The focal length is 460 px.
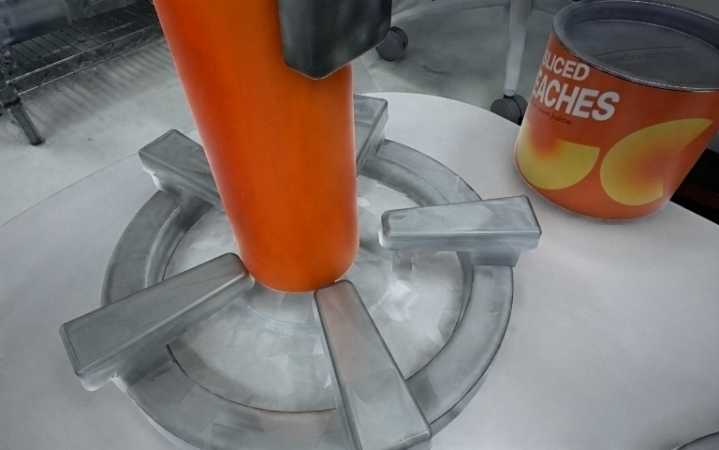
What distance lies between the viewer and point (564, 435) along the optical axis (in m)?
0.124

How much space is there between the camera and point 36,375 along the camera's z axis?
0.135 m

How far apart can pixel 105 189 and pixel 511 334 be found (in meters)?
0.164

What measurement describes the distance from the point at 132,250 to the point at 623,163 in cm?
16.6

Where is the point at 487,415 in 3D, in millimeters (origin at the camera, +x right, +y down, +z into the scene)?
(35, 53, 128)

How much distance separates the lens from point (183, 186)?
0.524 feet

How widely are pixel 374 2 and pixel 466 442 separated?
10.9 centimetres

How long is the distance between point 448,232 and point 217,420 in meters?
0.081

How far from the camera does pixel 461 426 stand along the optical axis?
4.95 inches

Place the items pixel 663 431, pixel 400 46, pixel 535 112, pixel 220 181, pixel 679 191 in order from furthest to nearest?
pixel 400 46 > pixel 679 191 > pixel 535 112 > pixel 663 431 > pixel 220 181

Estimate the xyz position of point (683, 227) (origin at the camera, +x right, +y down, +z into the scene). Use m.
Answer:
(0.123, 0.001, 0.174)

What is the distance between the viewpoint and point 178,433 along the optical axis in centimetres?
11.3

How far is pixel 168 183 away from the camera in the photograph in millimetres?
163

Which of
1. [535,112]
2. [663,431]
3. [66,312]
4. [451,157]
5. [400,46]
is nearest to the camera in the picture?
[663,431]

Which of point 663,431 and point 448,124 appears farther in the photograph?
point 448,124

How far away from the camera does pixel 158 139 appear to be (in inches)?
6.56

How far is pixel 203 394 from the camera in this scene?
120 mm

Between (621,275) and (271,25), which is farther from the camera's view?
(621,275)

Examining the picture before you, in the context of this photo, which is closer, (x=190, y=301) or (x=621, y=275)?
(x=190, y=301)

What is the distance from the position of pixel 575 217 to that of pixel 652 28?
0.250 feet

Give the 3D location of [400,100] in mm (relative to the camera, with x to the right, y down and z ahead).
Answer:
(20, -62, 230)

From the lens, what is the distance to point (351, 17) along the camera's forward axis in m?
0.075
